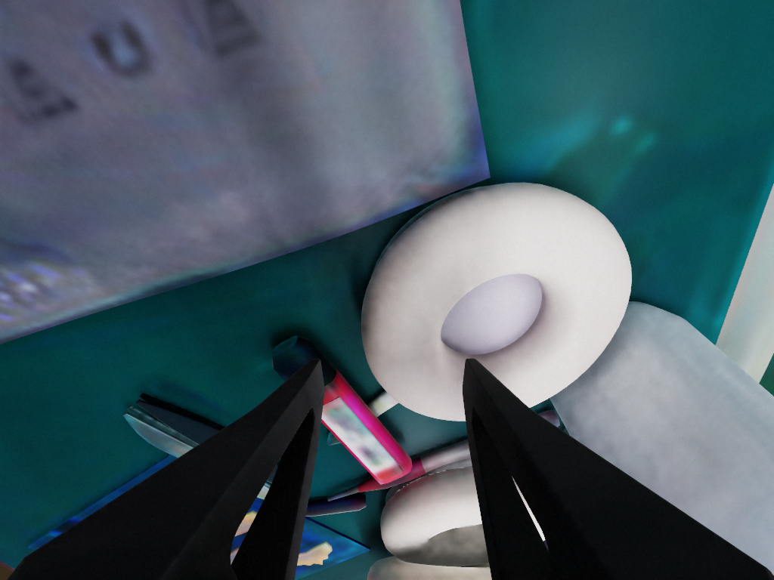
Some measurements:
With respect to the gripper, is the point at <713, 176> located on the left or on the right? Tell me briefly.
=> From what I can see, right.
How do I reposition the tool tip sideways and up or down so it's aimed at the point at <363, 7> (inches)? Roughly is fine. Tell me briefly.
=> 0in left and 4in up, roughly.
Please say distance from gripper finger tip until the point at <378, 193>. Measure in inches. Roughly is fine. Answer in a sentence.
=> That's about 2in.
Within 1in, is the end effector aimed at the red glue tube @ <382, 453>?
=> Nope
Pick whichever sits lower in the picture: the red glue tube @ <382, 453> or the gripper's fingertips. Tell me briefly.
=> In the picture, the red glue tube @ <382, 453> appears lower than the gripper's fingertips.
